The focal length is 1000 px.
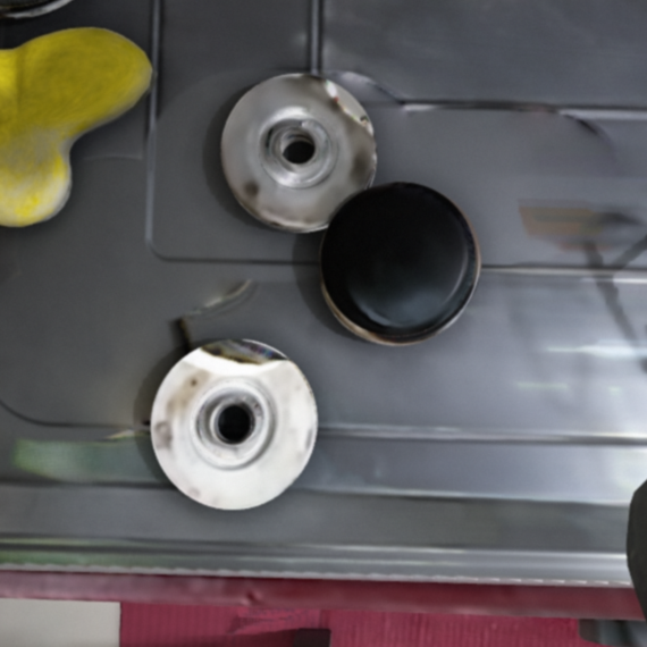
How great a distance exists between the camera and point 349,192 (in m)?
0.424

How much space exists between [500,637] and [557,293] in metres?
0.891

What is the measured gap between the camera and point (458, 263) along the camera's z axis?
0.411m

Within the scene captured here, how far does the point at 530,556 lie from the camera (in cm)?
41.7

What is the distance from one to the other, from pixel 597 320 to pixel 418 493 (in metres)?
0.108

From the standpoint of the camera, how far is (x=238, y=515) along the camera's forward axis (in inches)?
16.80

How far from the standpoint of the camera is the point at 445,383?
434 mm

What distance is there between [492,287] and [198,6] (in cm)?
18.4

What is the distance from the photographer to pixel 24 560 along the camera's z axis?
16.69 inches

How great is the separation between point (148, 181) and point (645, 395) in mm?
237

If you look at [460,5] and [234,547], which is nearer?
[234,547]

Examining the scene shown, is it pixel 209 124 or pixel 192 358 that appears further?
pixel 209 124

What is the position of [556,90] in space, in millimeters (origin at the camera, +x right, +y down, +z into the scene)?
(105, -105, 444)

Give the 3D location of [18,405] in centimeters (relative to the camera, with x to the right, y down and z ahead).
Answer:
(-13.2, 3.6, 43.9)

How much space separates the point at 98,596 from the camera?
0.449m

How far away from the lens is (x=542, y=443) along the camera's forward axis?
1.409ft

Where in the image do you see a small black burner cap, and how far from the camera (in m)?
(409, 258), 0.411 m
